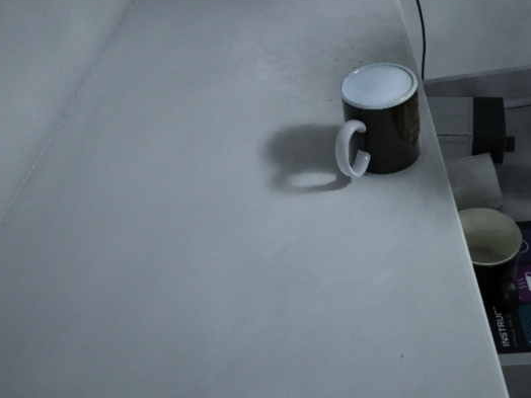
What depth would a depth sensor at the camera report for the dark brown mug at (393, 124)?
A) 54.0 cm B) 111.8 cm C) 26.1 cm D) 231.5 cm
A
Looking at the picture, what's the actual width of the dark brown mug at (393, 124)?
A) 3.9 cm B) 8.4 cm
B
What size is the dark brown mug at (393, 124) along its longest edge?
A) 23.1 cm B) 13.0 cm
B
